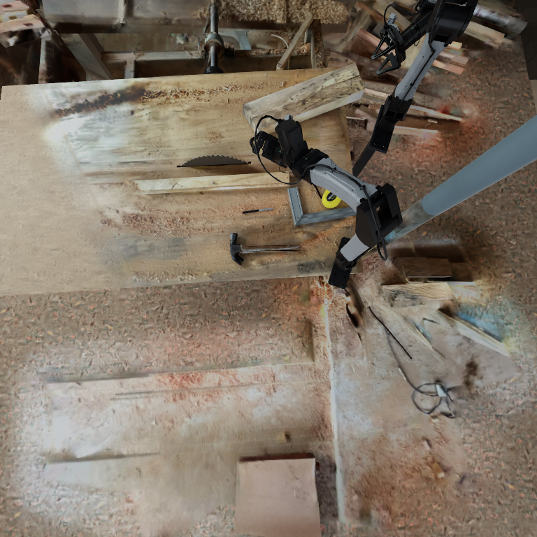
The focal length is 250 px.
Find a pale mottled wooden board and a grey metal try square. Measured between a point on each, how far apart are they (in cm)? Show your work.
Pale mottled wooden board: at (282, 103), depth ≈ 104.6 cm
Grey metal try square: at (316, 216), depth ≈ 101.9 cm
Offset across the image ≈ 50.1 cm
Depth offset = 104.6 - 101.9 = 2.7 cm
Distance = √(offset across the image² + depth offset²) = √(50.1² + 2.7²) = 50.2 cm
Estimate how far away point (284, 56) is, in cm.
114.2
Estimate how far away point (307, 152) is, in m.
0.700
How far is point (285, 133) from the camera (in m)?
0.652
